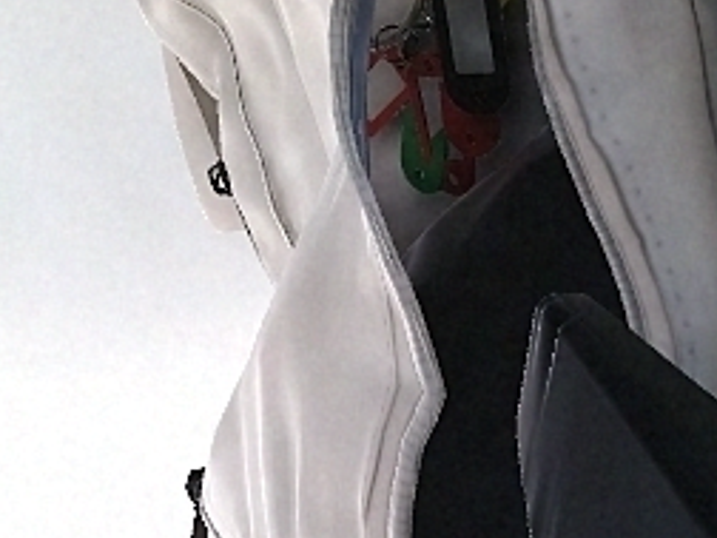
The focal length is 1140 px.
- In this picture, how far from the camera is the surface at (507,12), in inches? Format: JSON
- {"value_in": 12.5}
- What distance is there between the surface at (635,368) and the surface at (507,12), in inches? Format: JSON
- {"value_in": 9.0}
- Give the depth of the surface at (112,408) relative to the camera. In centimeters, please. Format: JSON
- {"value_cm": 83.5}
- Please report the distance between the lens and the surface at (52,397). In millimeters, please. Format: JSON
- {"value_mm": 944}
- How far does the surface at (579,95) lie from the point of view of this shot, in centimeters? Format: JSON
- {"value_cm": 15.0}
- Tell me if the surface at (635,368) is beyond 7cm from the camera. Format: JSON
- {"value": true}
